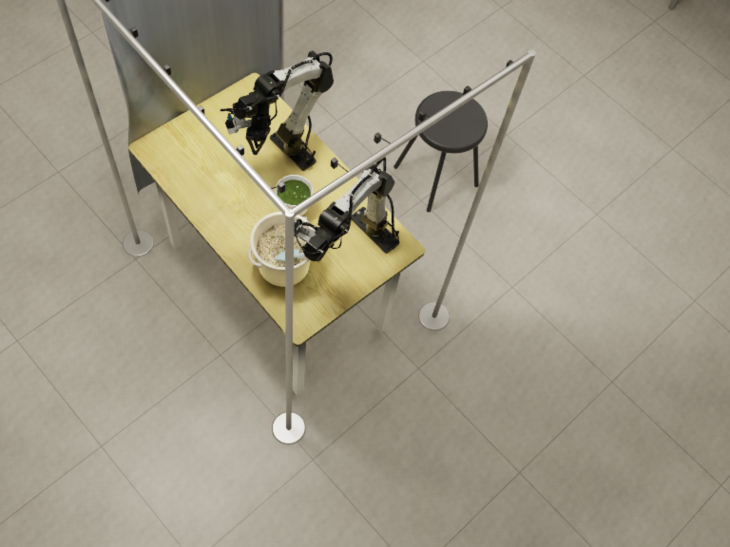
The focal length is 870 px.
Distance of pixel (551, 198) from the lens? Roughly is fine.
Its depth is about 4.2 m.
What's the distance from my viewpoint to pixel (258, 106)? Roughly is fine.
2.9 m from the camera.
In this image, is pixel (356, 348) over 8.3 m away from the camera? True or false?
False.
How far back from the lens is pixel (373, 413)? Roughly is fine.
I'd estimate 3.6 m.
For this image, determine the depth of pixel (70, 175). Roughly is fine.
Roughly 4.0 m from the viewpoint.
